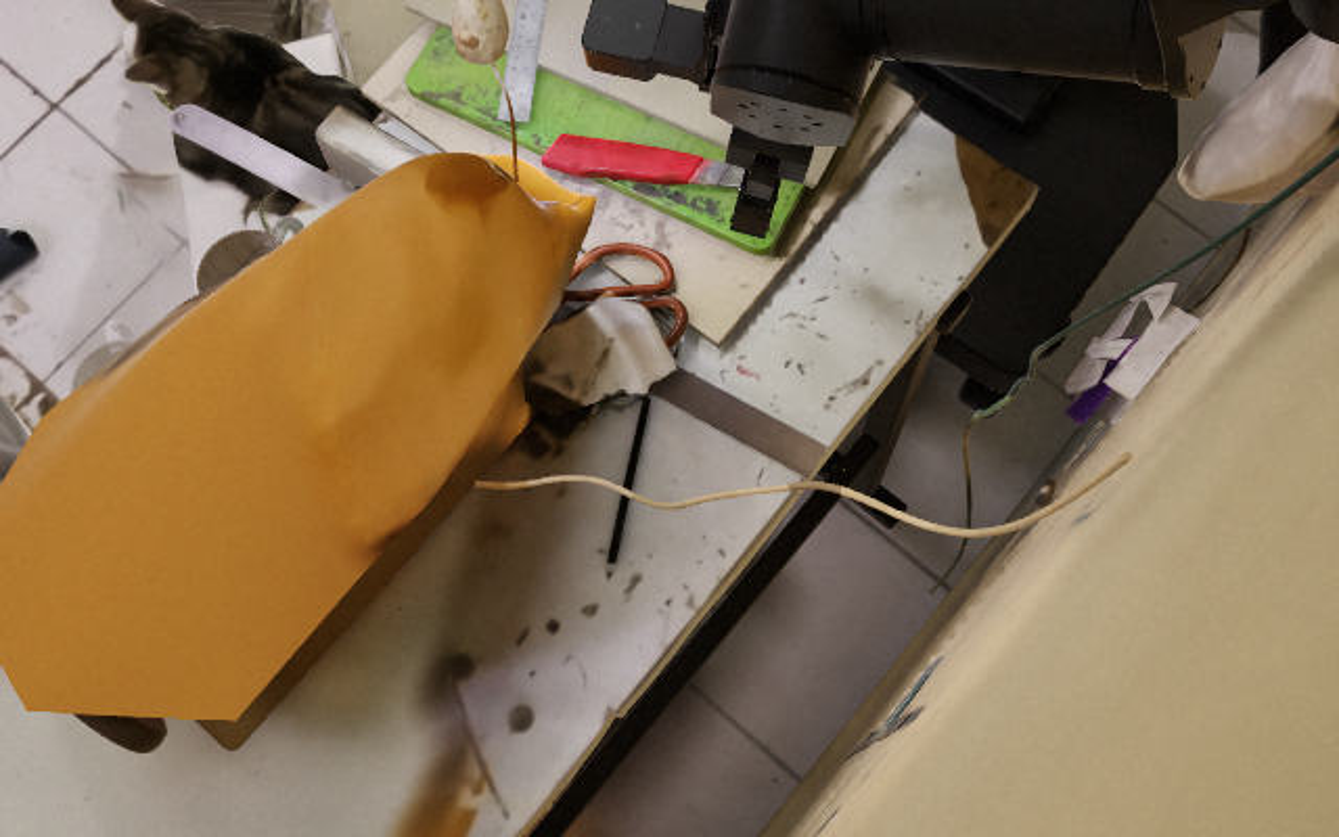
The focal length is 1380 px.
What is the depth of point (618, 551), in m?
1.056
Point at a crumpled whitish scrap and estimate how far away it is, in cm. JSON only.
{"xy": [593, 363], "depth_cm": 108.4}
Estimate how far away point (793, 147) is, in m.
0.875
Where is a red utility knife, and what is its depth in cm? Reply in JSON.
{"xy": [578, 155], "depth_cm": 111.3}
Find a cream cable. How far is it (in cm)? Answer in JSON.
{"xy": [925, 524], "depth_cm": 80.1}
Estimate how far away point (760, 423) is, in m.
1.082
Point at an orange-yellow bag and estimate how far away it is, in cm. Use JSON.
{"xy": [214, 480], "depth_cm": 87.7}
